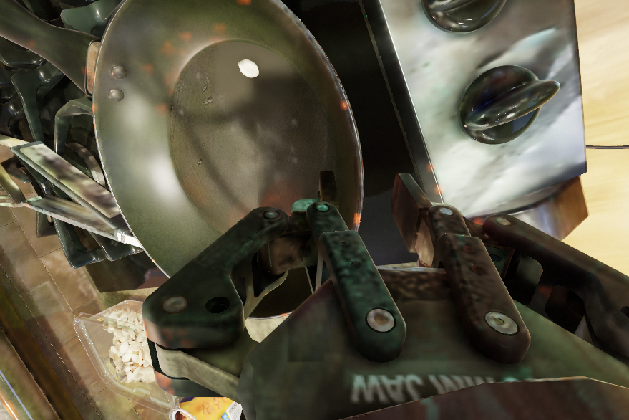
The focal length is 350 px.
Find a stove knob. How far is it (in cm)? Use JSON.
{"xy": [493, 118], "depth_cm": 19.7}
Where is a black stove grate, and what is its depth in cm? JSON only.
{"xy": [29, 87], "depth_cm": 36.4}
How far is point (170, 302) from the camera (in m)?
0.08
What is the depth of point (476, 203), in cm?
23.6
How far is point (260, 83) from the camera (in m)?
0.21
